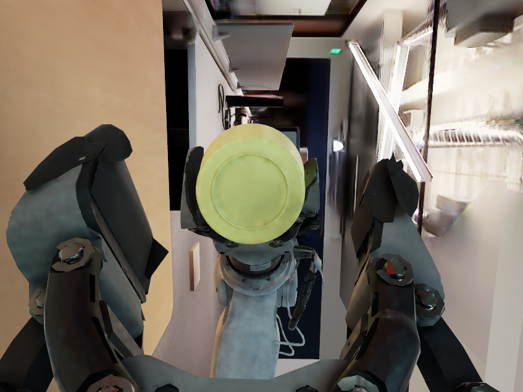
1. how far is the spot at x=7, y=136 away from the gripper tips
Report lengths in centimeters. A rough figure will do.
About 34 cm.
2. For the next grasp on the spot at x=275, y=302, shift left or shift right?
Right.
3. Give the distance from the end effector fingertips to the yellow plastic cup at x=265, y=180. Report lengths in centimeters. A rough figure will do.
About 3 cm.
4. Under 9.6 cm from my fingertips to the spot at x=279, y=248?
No.
5. What distance separates the spot at x=275, y=302 from the camera, in centimeters? A rough figure will do.
About 39 cm.
